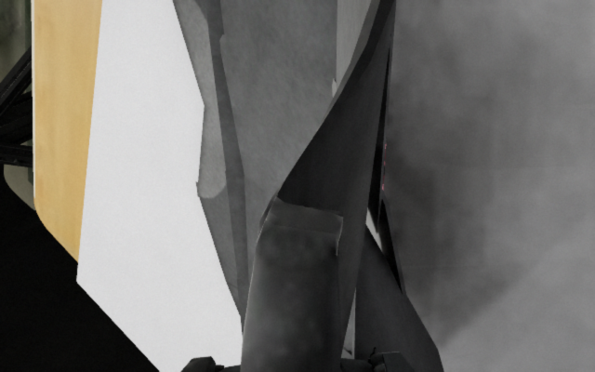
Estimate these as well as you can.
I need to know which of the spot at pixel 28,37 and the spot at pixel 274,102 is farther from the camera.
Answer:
The spot at pixel 28,37 sits farther back.
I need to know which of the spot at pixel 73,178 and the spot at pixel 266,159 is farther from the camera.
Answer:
The spot at pixel 73,178 sits farther back.
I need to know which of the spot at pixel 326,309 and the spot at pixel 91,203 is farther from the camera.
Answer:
The spot at pixel 91,203 sits farther back.
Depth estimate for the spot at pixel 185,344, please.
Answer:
578 mm from the camera.
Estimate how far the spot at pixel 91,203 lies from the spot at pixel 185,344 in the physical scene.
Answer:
approx 150 mm
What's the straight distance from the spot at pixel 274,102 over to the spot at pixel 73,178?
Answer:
Approximately 380 mm.
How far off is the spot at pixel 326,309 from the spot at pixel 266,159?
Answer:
It's about 223 mm.
